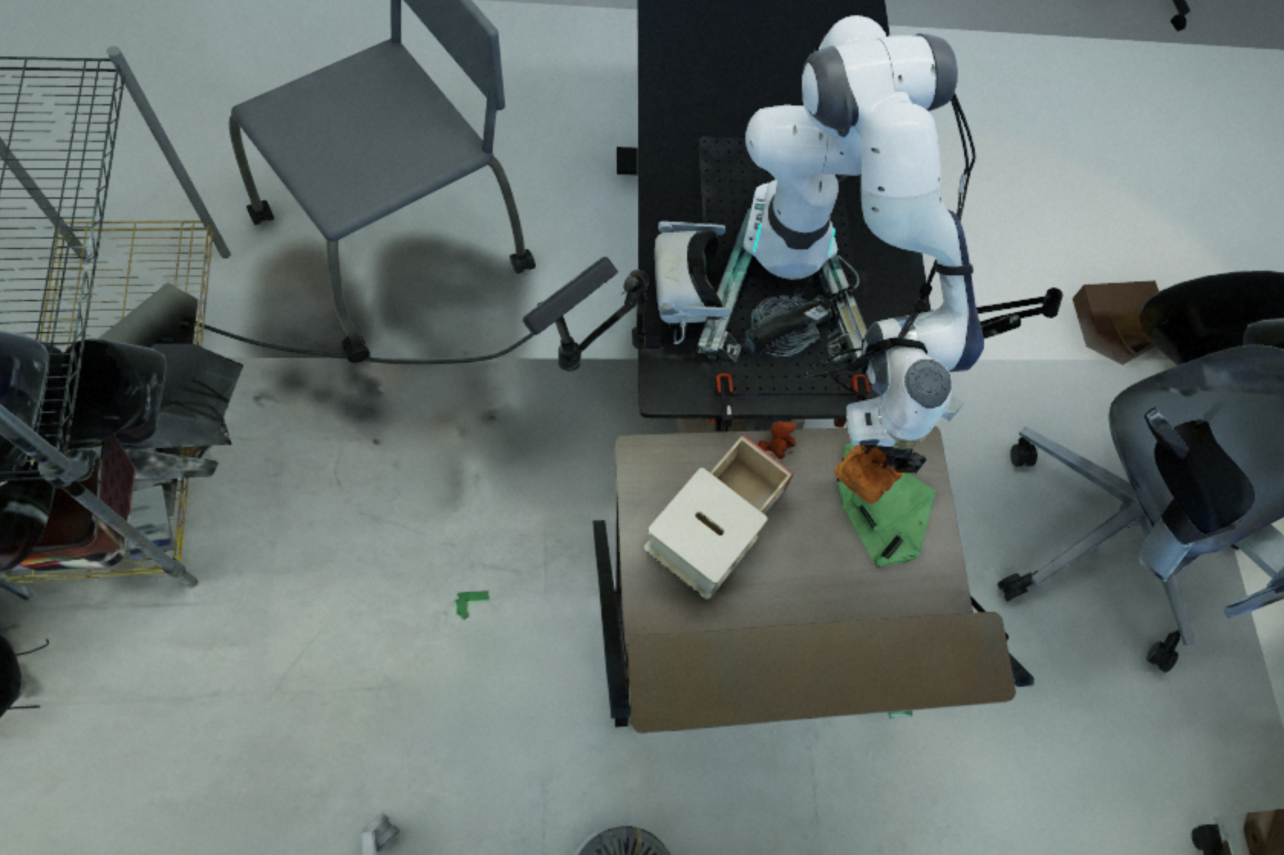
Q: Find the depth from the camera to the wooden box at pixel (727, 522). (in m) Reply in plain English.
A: Depth: 1.79 metres.
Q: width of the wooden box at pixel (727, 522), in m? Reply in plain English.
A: The wooden box at pixel (727, 522): about 0.15 metres.
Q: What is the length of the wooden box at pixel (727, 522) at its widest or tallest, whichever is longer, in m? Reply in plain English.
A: Somewhere around 0.27 metres.
